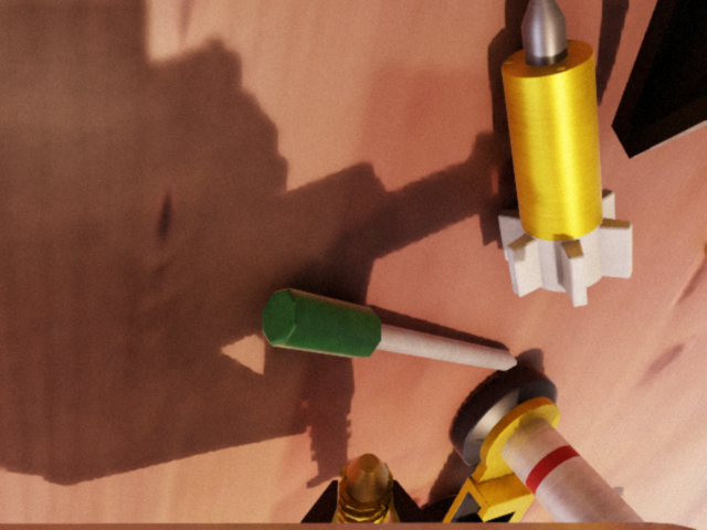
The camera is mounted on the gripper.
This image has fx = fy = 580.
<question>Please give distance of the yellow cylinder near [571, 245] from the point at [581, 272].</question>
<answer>0.7 centimeters</answer>
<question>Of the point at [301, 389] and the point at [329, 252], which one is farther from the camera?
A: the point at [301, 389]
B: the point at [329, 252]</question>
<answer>A</answer>
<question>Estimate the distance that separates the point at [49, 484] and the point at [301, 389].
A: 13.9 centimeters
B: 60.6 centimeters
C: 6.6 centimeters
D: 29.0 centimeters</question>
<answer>C</answer>
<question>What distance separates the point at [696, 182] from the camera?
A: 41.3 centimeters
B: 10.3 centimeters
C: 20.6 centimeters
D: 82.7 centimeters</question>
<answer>C</answer>
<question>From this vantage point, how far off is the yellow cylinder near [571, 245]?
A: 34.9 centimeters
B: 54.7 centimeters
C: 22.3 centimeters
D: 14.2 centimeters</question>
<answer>D</answer>
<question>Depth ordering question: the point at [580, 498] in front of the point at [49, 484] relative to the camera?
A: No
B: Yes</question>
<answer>A</answer>
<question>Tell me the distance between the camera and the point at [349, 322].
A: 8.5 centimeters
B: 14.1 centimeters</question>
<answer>B</answer>
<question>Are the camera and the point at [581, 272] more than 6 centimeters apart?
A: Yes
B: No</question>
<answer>A</answer>
